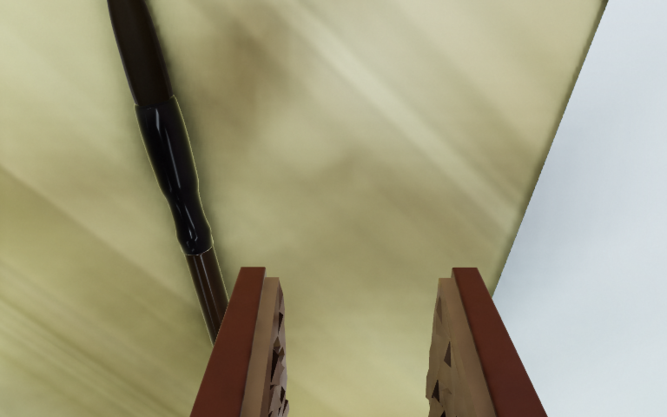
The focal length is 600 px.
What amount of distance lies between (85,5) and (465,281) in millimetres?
104

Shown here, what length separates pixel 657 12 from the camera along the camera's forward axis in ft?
0.411

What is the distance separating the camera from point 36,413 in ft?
0.618

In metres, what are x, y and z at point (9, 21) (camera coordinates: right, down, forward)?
(-0.073, -0.042, 0.134)

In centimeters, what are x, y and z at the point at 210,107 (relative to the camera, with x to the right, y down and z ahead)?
(-2.9, -2.4, 14.1)

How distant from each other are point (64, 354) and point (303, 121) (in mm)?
103

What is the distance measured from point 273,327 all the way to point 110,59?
9.1 centimetres

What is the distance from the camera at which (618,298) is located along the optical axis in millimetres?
158

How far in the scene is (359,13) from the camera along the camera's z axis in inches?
5.13

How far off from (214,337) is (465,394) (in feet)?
0.350

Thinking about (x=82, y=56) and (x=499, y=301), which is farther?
(x=499, y=301)

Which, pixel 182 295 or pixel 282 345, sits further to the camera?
pixel 182 295

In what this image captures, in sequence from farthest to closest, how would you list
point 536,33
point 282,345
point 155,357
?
point 155,357 → point 536,33 → point 282,345

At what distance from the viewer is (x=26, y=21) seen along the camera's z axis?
13.4 centimetres

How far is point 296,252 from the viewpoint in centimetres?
15.8

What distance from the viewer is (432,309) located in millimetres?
165

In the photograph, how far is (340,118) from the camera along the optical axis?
141mm
